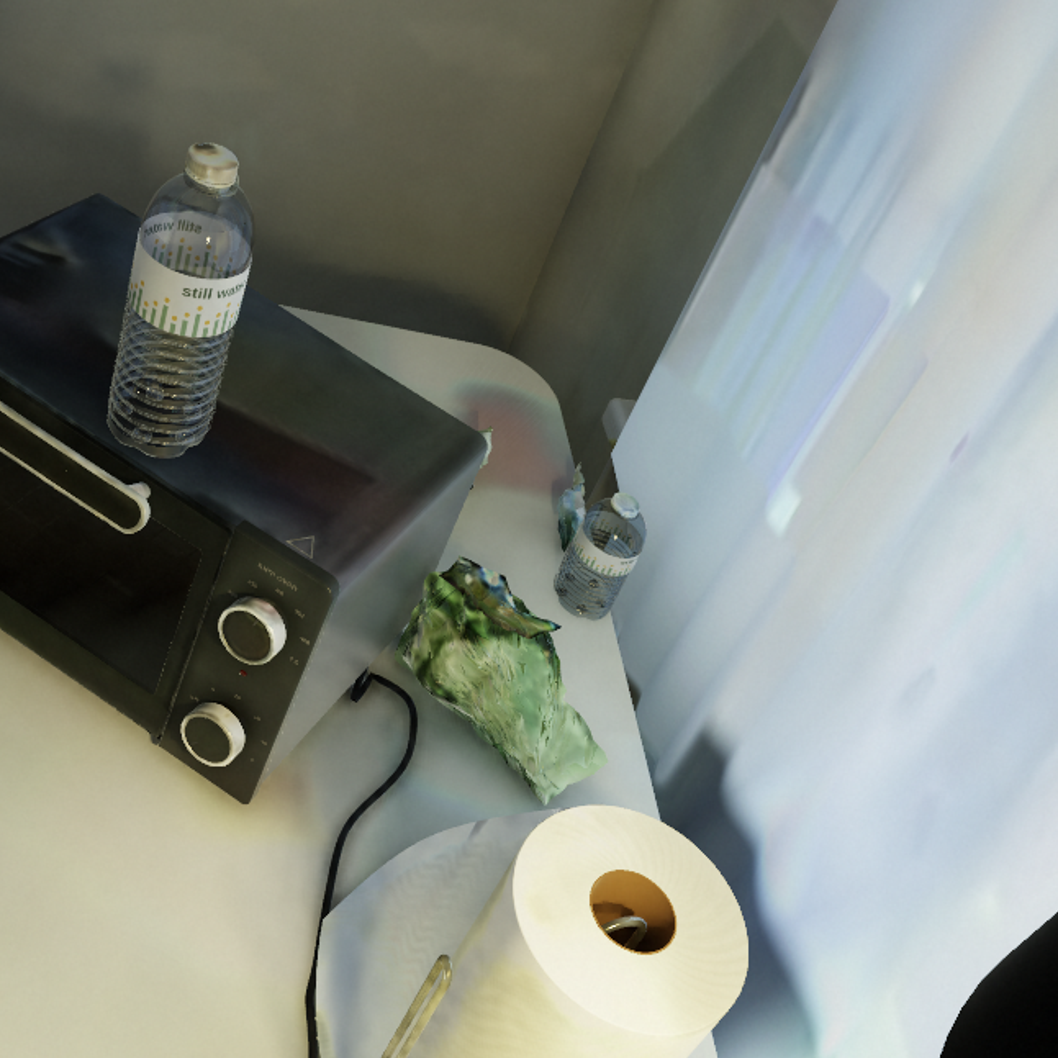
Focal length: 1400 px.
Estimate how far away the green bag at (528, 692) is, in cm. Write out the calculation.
Physical span: about 18.3 cm
Edge pixels: (422, 589), (604, 765)
Apparent span = sqrt((604 - 422)^2 + (765 - 589)^2) = 253 px
Depth = focal length * physical span / apparent span = 1400 * 18.3 / 253 = 101.3 cm
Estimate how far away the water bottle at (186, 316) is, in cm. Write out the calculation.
Physical span: about 6.2 cm
Edge pixels: (126, 304), (235, 326)
Apparent span = sqrt((235 - 126)^2 + (326 - 304)^2) = 111 px
Depth = focal length * physical span / apparent span = 1400 * 6.2 / 111 = 78.2 cm
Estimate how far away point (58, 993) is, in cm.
80.2
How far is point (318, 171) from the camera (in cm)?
174.8
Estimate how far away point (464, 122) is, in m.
1.736
